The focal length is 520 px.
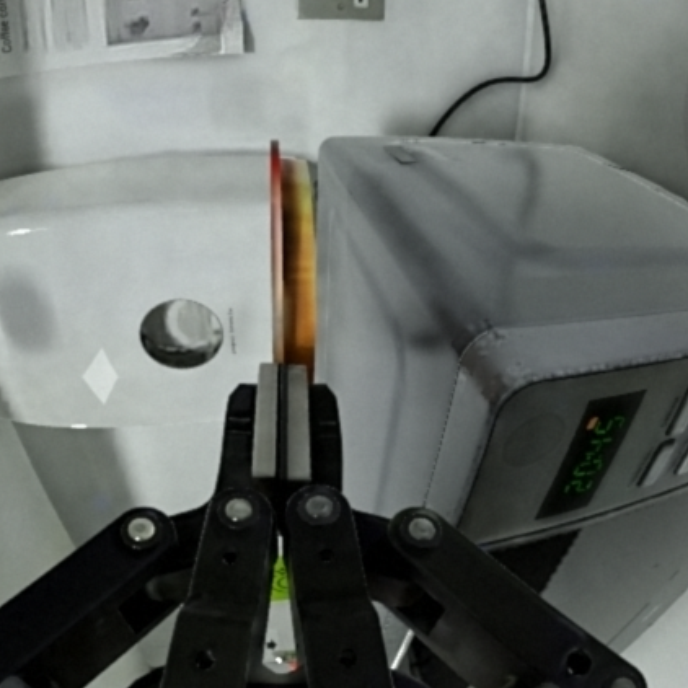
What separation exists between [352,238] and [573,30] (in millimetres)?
340

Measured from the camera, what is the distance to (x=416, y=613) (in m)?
0.097

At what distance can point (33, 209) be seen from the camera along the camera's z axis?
362 millimetres

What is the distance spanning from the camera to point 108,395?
0.461 meters

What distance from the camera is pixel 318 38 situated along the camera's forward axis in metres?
0.432

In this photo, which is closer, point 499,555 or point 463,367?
point 463,367

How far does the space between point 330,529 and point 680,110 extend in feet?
1.259

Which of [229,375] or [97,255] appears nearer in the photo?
[97,255]

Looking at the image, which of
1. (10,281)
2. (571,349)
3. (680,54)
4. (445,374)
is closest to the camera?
(571,349)

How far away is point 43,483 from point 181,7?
704mm

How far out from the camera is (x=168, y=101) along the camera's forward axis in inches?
17.22

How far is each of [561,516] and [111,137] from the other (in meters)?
0.488

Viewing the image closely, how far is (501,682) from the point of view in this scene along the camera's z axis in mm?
79

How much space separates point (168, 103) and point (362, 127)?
0.643ft

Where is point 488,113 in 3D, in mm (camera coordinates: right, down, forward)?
(162, -245, 509)

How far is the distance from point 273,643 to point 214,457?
2.491ft

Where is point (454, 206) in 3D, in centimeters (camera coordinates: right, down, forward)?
(5.2, -6.3, 23.3)

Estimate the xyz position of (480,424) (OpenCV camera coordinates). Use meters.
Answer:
(0.037, 0.022, 0.138)

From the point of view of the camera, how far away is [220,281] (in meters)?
0.417

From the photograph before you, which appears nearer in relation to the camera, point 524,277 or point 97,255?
point 524,277

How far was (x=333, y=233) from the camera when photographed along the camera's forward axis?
322 mm

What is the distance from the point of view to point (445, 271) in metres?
0.176

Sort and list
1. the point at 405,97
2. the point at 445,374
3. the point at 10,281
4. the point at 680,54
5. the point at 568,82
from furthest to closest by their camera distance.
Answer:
1. the point at 405,97
2. the point at 568,82
3. the point at 10,281
4. the point at 680,54
5. the point at 445,374
